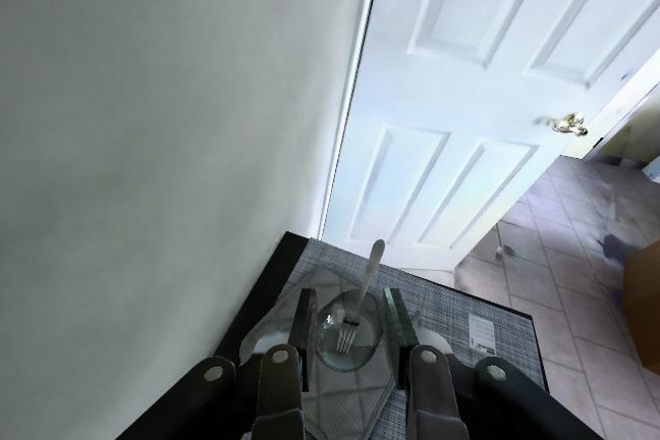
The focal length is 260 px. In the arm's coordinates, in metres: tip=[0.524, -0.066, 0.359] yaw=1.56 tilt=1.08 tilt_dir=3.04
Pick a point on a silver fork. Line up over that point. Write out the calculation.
Silver fork: at (352, 320)
Spot straight below the gripper: (305, 399)
Offset right in the picture ≈ 0.053 m
Offset up in the picture ≈ 0.087 m
Picture right, in the arm's axes = (cos(yaw), sin(yaw)) = (cos(1.56), sin(1.56)) = (0.011, 1.000)
Picture up, in the arm's axes = (-sin(yaw), cos(yaw)) = (-1.000, 0.011)
Move = offset right × picture right + offset up × picture up = 0.053 × (0.011, 1.000) + 0.087 × (-1.000, 0.011) = (-0.086, 0.054) m
Goal = tip + move = (0.524, -0.066) + (-0.086, 0.054) = (0.438, -0.012) m
Length of the move = √((-0.086)² + 0.054²) = 0.102 m
Lined up to begin with (within 0.02 m)? 0.102 ≥ 0.02, so no
